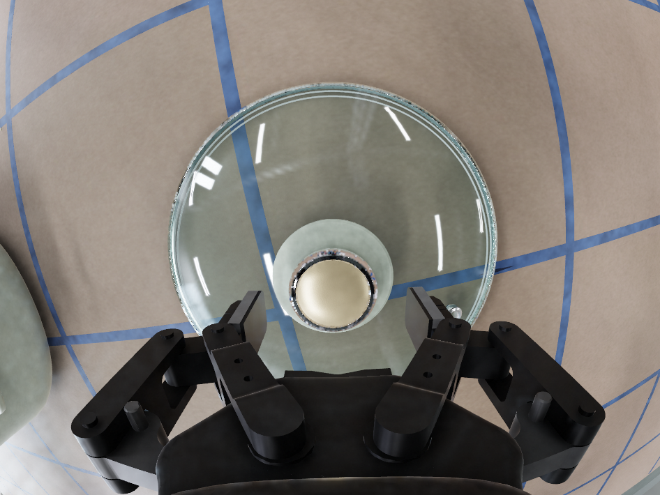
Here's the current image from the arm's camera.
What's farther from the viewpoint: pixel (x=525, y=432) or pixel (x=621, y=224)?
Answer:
pixel (x=621, y=224)
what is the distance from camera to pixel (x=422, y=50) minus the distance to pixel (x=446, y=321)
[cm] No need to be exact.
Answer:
7 centimeters
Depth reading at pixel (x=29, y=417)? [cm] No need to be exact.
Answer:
20 centimeters
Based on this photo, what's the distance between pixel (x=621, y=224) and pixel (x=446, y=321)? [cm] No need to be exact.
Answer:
25 centimeters
